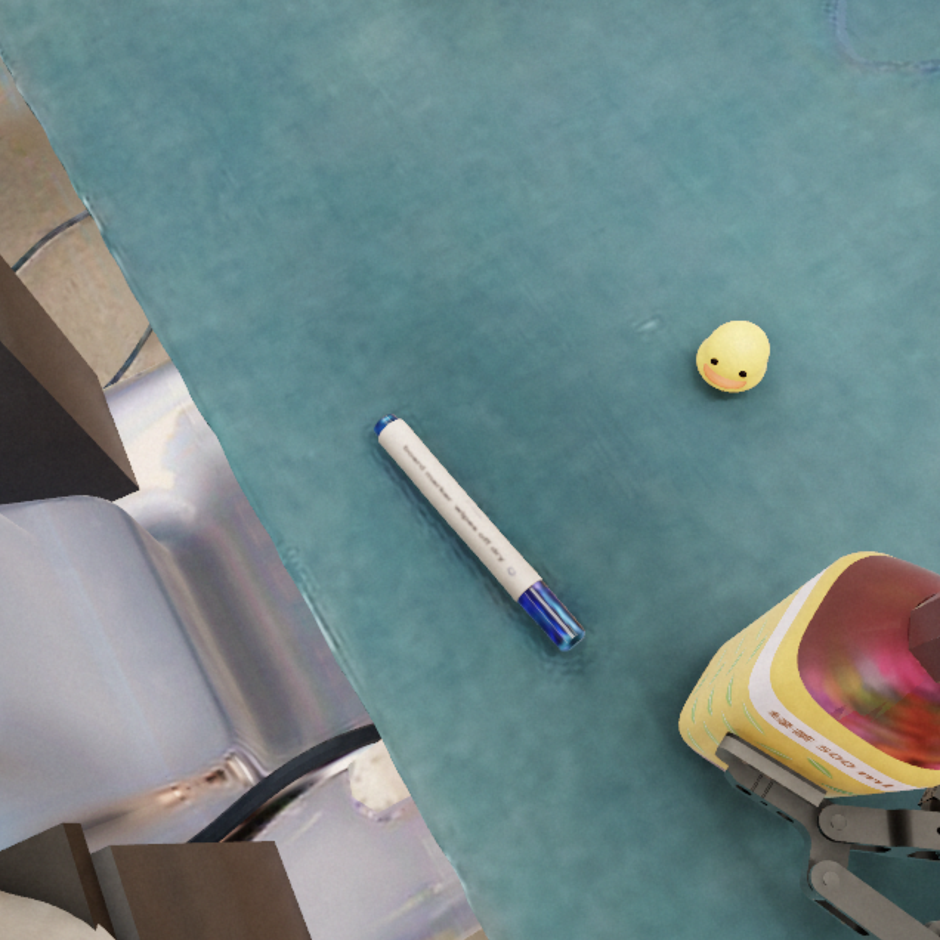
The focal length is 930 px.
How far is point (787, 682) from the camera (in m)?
0.283
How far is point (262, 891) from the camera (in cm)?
68.4
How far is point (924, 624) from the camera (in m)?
0.242
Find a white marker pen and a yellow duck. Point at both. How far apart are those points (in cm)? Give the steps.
White marker pen: at (424, 463), depth ≈ 46.1 cm
Yellow duck: at (739, 371), depth ≈ 45.6 cm
Difference in the image plane ≈ 16.1 cm
Depth difference = 46.1 - 45.6 = 0.5 cm
Total distance = √(difference in the image plane² + depth difference²) = √(16.1² + 0.5²) = 16.1 cm
